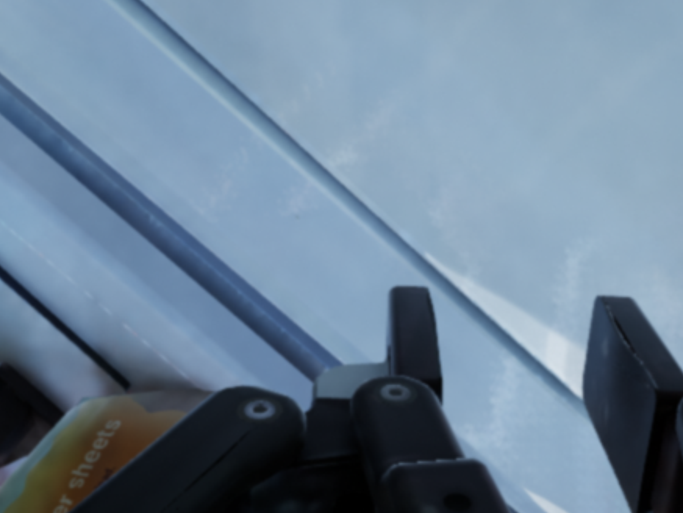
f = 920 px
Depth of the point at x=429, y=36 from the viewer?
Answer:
That's 12 inches.
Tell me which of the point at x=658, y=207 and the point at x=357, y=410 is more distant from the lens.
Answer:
It's the point at x=658, y=207.
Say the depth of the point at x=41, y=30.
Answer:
It's 15 inches away.
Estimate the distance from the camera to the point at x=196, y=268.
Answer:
20 inches from the camera.
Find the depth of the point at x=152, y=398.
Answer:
Its depth is about 21 inches.
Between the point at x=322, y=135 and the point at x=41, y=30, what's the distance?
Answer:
Straight line: 5 inches.
